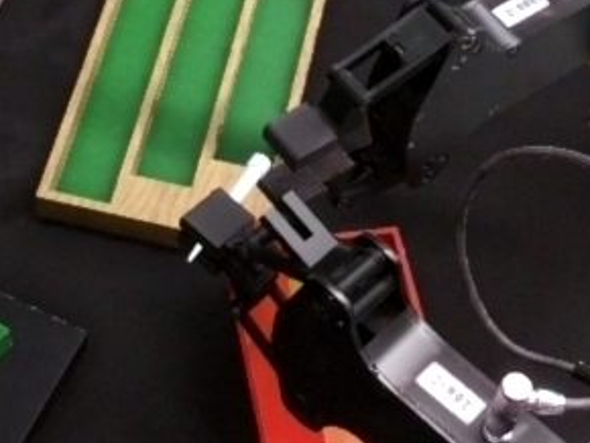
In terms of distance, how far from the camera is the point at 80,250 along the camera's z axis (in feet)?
2.445

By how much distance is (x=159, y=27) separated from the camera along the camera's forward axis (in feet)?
2.706

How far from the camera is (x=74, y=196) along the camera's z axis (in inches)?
29.16

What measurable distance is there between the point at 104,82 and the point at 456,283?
215 millimetres

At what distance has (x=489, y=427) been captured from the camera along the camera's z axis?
0.450 metres

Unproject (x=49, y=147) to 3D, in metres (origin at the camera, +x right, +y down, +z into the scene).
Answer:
(-0.128, -0.039, 0.777)

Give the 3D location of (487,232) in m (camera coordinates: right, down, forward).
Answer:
(0.098, 0.005, 0.777)

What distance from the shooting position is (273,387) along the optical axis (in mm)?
641

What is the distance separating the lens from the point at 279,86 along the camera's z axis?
0.811 metres

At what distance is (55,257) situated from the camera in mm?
742

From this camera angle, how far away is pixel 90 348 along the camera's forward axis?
0.717 metres

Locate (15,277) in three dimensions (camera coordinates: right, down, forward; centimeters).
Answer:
(-13.8, 2.8, 73.3)

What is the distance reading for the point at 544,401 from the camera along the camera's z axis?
436mm
